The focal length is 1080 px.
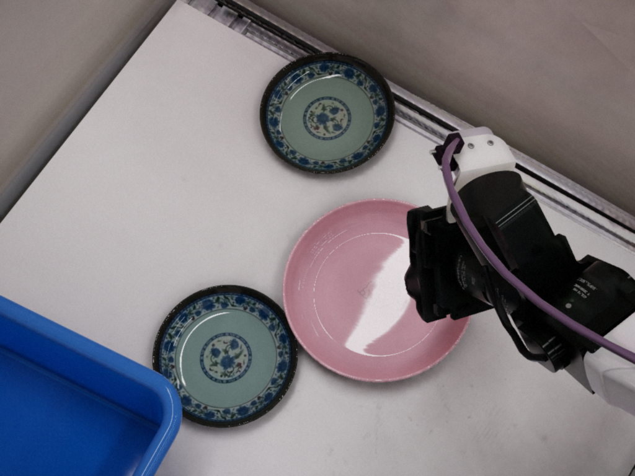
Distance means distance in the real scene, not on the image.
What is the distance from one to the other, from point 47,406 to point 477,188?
1.771ft

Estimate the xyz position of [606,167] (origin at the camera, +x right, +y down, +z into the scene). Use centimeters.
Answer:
(30.6, -7.5, 115.0)

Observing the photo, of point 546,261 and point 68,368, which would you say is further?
point 68,368

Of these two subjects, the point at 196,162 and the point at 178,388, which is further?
the point at 196,162

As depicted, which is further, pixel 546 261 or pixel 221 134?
pixel 221 134

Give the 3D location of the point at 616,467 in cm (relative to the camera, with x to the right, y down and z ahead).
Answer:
(29.5, 22.6, 106.8)

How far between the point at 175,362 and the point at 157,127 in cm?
27.7

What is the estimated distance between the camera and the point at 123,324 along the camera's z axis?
3.784 ft

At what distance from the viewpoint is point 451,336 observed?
3.632 feet

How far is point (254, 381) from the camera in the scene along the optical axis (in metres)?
1.117

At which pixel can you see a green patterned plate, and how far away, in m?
(321,126), 1.214 m

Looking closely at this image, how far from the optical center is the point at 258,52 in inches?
49.53

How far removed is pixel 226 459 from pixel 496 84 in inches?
18.85

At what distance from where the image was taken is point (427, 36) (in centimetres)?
114.1

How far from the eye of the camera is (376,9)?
1160 millimetres

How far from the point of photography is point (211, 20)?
4.190 ft

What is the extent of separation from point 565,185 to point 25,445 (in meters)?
0.649

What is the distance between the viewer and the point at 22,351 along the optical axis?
1.121 metres
